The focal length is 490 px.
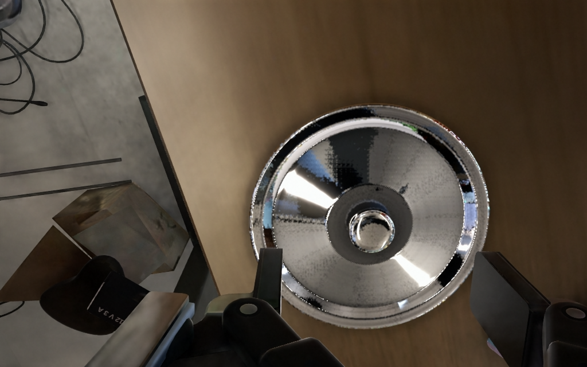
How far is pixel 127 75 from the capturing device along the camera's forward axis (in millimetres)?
866

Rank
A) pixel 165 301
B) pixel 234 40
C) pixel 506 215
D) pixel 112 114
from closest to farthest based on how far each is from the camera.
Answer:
pixel 165 301 → pixel 234 40 → pixel 506 215 → pixel 112 114

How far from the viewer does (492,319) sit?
14.7cm

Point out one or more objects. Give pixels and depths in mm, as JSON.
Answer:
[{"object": "silver pot lid", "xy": [399, 196], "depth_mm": 197}]

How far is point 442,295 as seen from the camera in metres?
0.210

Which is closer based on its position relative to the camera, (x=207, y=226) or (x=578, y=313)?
(x=578, y=313)

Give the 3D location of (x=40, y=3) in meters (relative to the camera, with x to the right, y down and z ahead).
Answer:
(-0.424, -0.302, 0.825)

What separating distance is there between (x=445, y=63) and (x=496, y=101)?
0.083 ft

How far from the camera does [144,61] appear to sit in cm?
18.6

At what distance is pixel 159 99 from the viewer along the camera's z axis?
190 millimetres

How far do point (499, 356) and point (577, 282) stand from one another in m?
0.048

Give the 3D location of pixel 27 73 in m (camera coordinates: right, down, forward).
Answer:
(-0.467, -0.194, 0.863)

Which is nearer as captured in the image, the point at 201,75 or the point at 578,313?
the point at 578,313

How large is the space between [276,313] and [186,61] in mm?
112

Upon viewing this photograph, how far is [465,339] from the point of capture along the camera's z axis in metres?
0.222

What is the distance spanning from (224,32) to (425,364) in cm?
16.9

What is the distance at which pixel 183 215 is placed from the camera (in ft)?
2.965

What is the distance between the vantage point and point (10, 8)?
80.3cm
